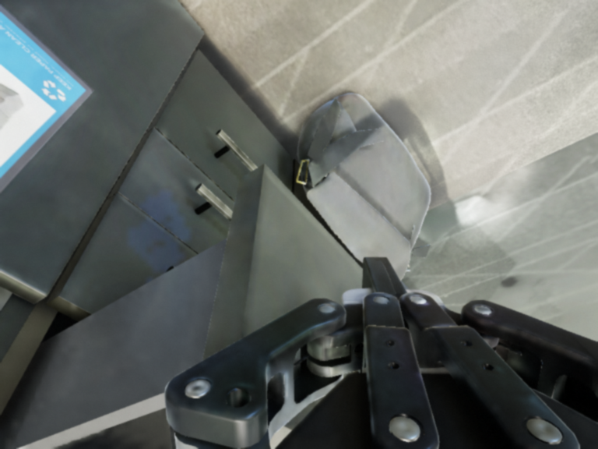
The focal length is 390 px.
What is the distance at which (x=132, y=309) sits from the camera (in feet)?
0.871

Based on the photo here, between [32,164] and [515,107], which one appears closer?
[32,164]

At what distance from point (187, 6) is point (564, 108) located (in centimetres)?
87.8

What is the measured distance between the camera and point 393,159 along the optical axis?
0.933 metres

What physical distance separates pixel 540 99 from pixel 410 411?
1.046 m

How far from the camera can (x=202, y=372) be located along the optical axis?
92 mm

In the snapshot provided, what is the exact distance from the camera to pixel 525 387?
0.082 meters

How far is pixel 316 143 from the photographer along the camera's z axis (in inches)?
29.37

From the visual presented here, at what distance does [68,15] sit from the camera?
482 millimetres

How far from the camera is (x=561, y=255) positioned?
4.166ft

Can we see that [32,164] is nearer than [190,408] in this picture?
No

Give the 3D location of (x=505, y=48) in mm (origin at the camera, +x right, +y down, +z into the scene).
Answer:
(441, -374, 835)

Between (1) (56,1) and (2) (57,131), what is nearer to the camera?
(2) (57,131)

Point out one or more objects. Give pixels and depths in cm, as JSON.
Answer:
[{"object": "grey container", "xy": [354, 154], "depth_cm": 84.9}, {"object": "drawer", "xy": [172, 203], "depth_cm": 49.3}]

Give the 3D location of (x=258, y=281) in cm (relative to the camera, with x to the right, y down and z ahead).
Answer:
(-1.8, 2.5, 17.4)

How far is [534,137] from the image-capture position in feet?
3.209

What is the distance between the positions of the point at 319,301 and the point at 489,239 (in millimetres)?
1250

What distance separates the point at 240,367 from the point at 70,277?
309 mm
